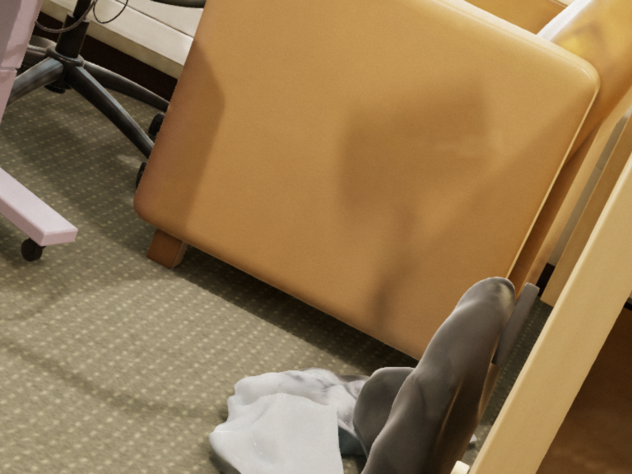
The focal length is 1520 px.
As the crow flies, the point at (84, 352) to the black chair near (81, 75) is 0.97 m.
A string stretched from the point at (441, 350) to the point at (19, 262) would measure 0.83 m.
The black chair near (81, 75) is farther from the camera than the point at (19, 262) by 0.59 m.
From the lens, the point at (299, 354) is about 2.77 m away.
